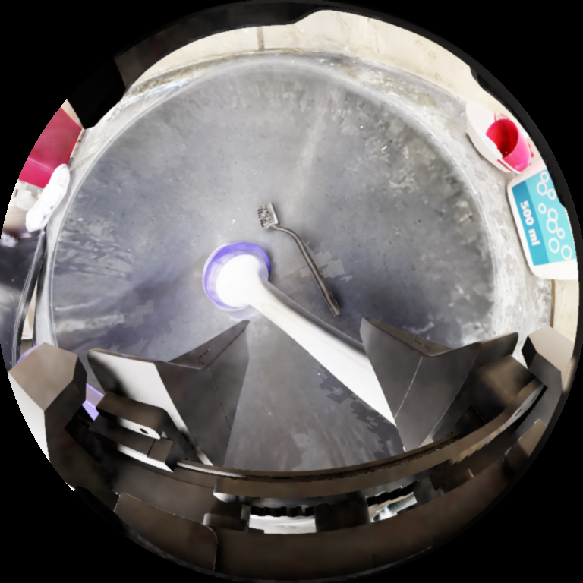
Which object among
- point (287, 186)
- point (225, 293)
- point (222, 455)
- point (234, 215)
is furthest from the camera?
point (234, 215)

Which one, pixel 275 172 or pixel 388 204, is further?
pixel 275 172

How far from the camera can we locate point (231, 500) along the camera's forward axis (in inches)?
0.85

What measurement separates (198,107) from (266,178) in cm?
13.3

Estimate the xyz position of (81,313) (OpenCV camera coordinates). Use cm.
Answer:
(-26.0, 2.7, 15.6)

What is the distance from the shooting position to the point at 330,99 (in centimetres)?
14.0

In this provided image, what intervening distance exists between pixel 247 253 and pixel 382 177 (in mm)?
178

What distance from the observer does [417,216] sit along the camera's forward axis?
0.176 metres

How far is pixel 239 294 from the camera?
0.222 metres

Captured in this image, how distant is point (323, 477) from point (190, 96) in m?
0.297

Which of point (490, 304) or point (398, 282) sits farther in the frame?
point (398, 282)

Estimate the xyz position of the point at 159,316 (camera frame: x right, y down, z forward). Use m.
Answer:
(-0.186, 0.035, 0.245)

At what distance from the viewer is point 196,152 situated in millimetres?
201

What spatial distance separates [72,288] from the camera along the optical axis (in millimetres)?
144

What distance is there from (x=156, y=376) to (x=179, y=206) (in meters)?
0.275

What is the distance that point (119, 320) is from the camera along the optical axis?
204 mm

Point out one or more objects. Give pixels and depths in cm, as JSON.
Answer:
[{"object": "black scrub brush", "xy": [263, 210], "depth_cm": 24.7}]

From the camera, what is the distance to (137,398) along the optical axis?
0.037 m
